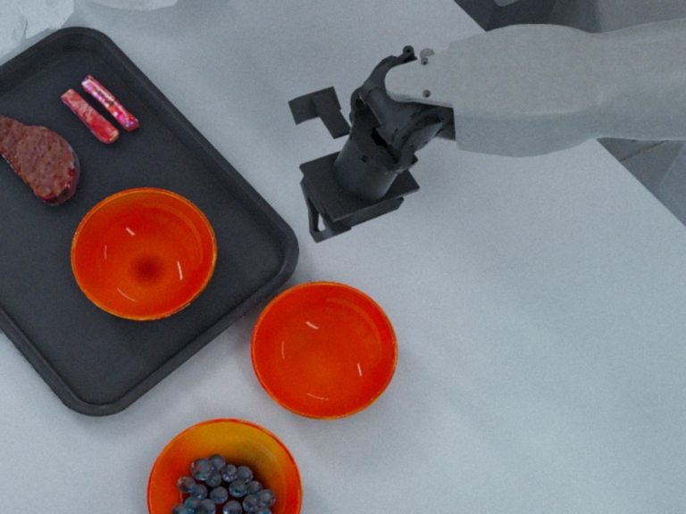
What's the range from the camera to the meat slab at (54, 172)? (Unit: feet) Answer: Approximately 4.8 feet.
Measured from the camera, is point (547, 398) farther than point (567, 77)? Answer: yes
How far is the red strip at (125, 115) from where the picture was taken? (Unit: feet) Answer: Estimated at 4.9 feet.
